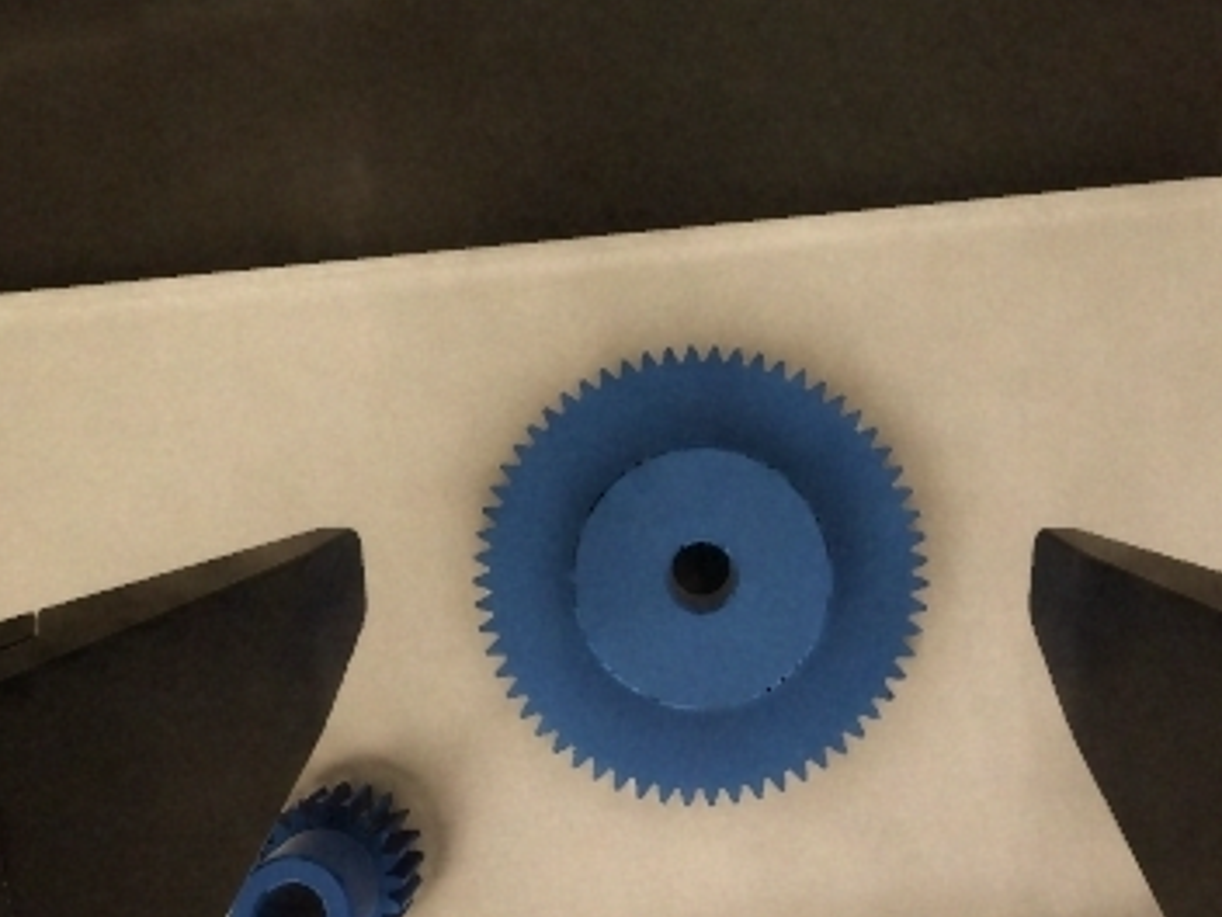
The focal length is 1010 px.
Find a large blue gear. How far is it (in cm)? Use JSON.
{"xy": [633, 477], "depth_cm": 12.9}
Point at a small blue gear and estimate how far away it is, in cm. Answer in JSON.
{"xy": [362, 880], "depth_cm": 12.9}
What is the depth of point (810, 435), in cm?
14.1
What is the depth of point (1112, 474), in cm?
15.0
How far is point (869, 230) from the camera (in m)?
0.154
